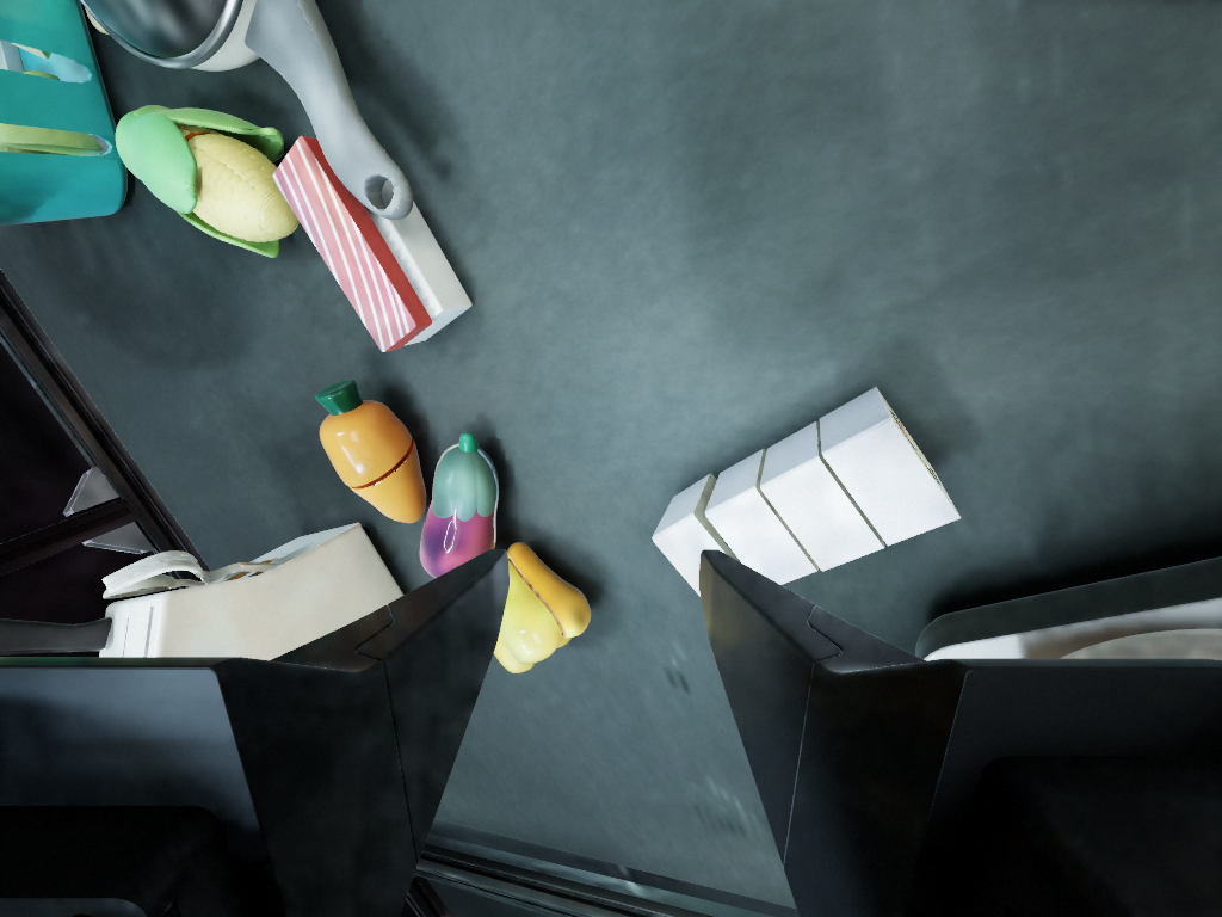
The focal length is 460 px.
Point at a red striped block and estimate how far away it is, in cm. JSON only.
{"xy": [307, 177], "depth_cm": 17.7}
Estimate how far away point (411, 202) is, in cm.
16.9
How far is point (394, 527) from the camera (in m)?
0.296
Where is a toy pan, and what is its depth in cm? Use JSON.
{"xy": [316, 84], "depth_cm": 16.1}
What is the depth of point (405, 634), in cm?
6.7
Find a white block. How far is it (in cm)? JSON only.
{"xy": [864, 439], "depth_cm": 13.8}
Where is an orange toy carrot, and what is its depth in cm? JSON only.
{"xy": [372, 449], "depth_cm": 22.5}
